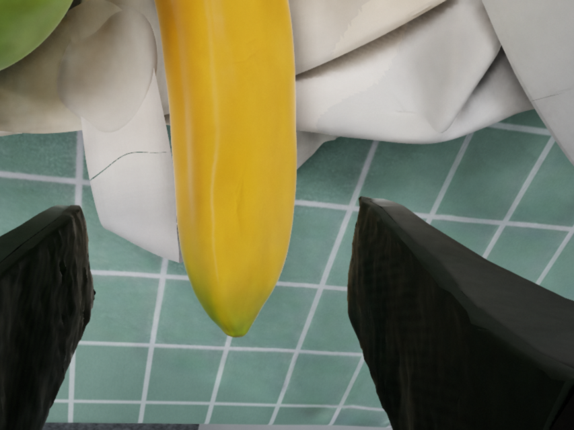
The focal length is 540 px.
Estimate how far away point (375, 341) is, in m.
0.098
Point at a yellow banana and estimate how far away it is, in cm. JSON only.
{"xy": [206, 50], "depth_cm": 13.1}
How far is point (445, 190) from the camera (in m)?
0.238
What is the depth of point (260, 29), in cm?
13.2
